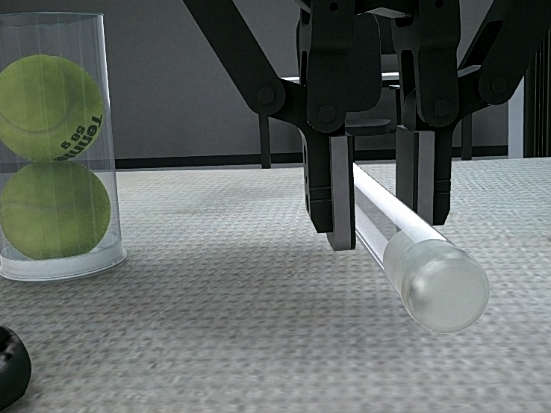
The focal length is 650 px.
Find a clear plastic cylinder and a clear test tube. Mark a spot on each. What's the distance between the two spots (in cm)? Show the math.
Clear plastic cylinder: at (27, 132), depth ≈ 35.9 cm
Clear test tube: at (393, 229), depth ≈ 17.0 cm
Difference across the image ≈ 18.5 cm
Depth difference = 35.9 − 17.0 = 18.9 cm
Distance = √(difference across the image² + depth difference²) = √(18.5² + 18.9²) = 26.4 cm
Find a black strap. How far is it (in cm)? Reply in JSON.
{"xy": [4, 376], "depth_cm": 22.6}
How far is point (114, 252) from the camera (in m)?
0.405
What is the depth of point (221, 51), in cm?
18.6
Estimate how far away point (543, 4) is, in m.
0.194
